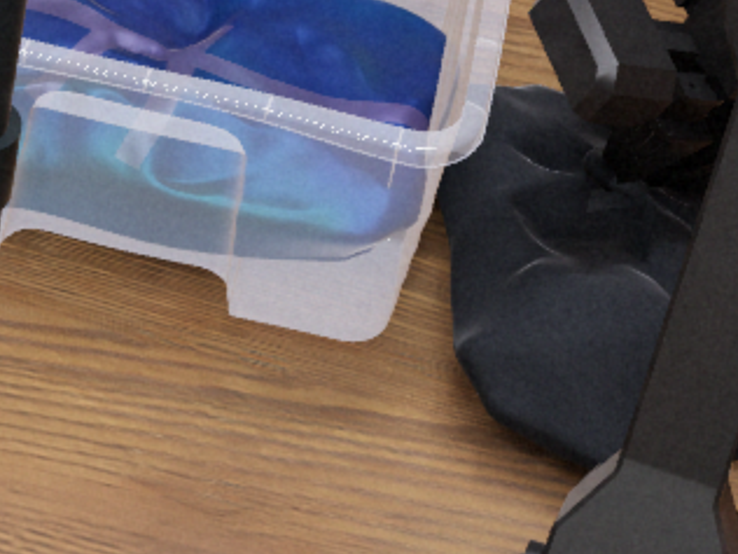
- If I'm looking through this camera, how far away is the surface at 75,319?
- 6 ft
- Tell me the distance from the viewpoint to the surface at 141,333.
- 6 ft
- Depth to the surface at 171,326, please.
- 6 ft
